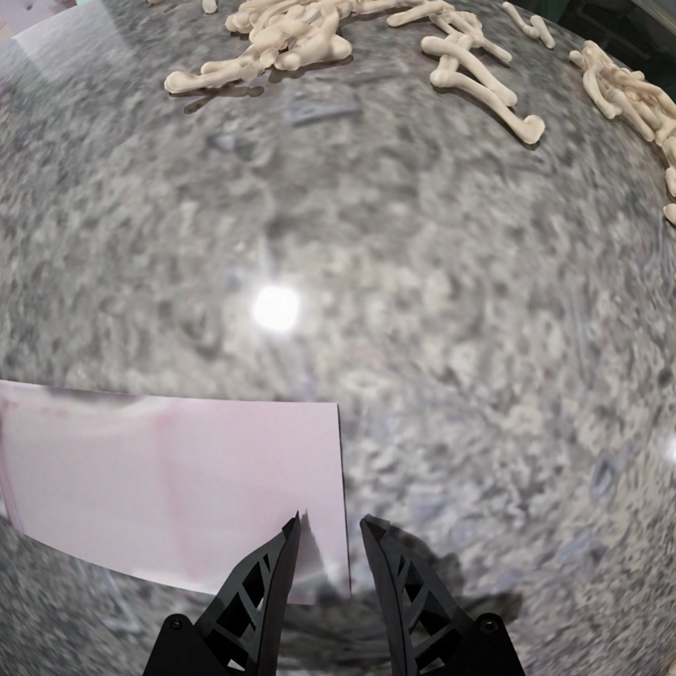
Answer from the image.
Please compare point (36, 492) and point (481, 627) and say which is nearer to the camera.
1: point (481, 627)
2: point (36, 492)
1
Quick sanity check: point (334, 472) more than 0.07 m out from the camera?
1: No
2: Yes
2
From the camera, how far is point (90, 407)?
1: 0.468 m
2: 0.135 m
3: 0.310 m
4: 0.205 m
2
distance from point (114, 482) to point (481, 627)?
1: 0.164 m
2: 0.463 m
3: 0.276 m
1
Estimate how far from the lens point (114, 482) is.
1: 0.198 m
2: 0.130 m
2
